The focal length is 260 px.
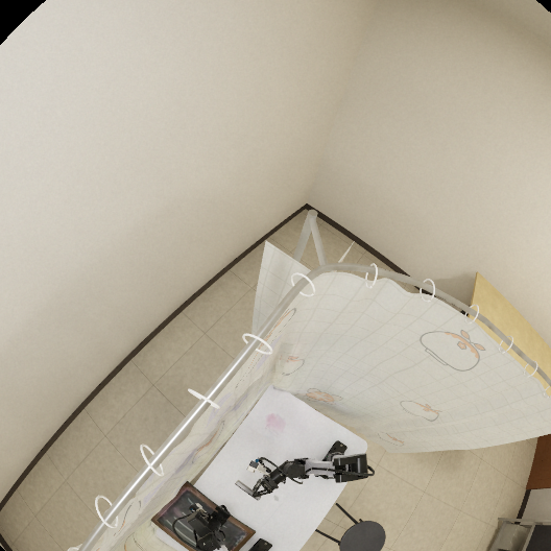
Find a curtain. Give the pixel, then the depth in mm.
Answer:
[363,350], 862 mm

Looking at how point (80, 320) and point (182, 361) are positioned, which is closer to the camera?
point (80, 320)

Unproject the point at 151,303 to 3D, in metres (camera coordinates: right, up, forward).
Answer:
(-0.873, -0.182, 1.719)

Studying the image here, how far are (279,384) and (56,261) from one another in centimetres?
115.9

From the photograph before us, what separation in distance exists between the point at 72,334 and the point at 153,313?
2.295 ft

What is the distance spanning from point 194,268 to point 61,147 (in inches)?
54.52

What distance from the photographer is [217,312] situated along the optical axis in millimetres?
2204

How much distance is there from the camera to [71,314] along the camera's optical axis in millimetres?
1094

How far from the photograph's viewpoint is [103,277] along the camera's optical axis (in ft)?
3.913

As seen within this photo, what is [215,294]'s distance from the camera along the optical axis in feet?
7.537

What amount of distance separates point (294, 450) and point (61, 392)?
5.067 feet

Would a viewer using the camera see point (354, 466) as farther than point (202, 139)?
No

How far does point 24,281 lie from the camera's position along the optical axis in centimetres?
75.4

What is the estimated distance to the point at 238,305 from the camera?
2.275m

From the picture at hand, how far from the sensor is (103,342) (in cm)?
145.0

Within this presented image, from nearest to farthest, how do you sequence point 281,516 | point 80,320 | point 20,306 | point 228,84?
point 20,306, point 281,516, point 228,84, point 80,320

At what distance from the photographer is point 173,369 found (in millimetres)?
1865

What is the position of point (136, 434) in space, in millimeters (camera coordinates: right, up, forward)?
(-1059, -1148, 1521)
